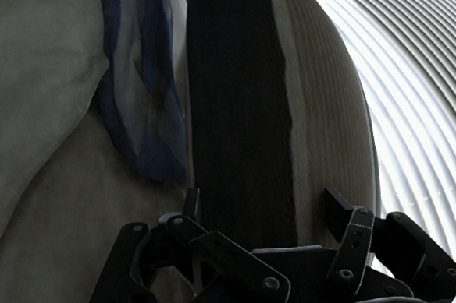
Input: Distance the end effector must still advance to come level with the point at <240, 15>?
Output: Close to 3.9 cm.
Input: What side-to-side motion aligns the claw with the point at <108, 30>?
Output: 10.2 cm left, more or less.
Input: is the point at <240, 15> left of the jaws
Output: Yes.
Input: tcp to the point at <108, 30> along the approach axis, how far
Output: 1.6 cm or so.
